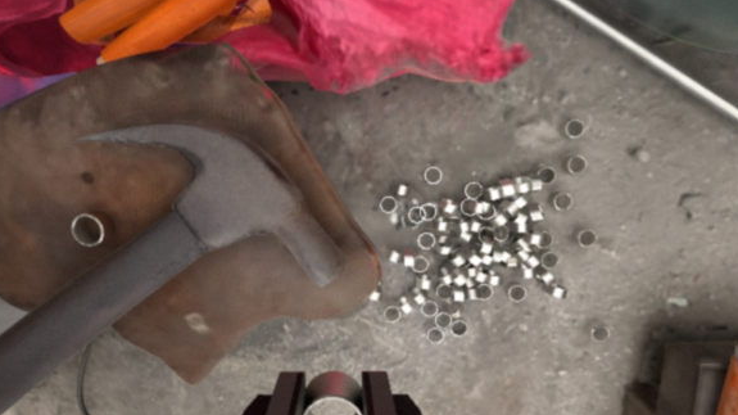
Could you estimate how far the orange rod at pixel (87, 19) is from the camera, in cm? Answer: 19.6
What depth does the camera see the point at (4, 208) at, in cm? Answer: 13.8
Which one's nearer, the point at (467, 53) or the point at (335, 265)? Answer: point at (335, 265)
What depth would a depth sensor at the camera report for the point at (440, 50), in cm? Answer: 18.5
The point at (55, 210) — depth, in cm? Answer: 13.9
